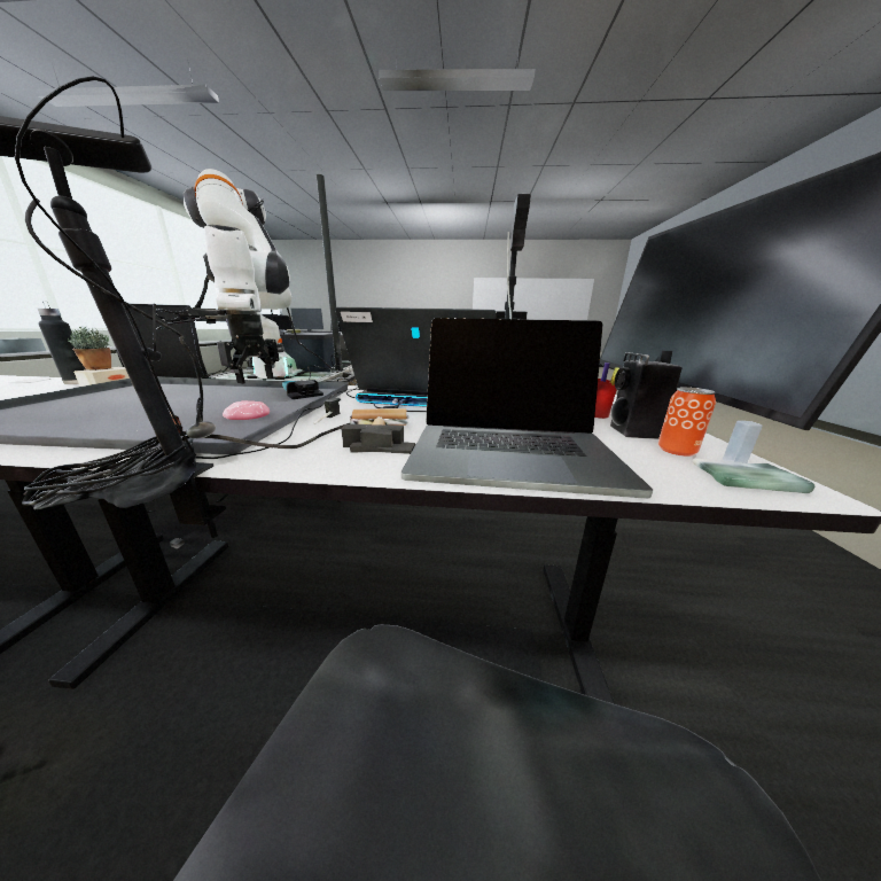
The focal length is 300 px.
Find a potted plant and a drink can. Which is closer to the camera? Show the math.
Potted plant: pixel (94, 356), depth ≈ 109.7 cm
Drink can: pixel (699, 405), depth ≈ 53.6 cm
Depths: 53.6 < 109.7
Closer: drink can
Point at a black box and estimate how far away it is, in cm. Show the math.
Position in the image: (650, 391)
Endpoints: (627, 436), (652, 361)
Span in pixels = sqrt((652 - 627)^2 + (436 - 361)^2) = 79 px
True span ≈ 16.1 cm
Depth = focal length * true span / span in pixels = 300 * 16.1 / 79 = 61.1 cm
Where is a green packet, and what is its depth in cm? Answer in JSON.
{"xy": [733, 470], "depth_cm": 49.3}
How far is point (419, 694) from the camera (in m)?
0.367
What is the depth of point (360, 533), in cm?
152.1
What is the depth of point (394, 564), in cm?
132.9
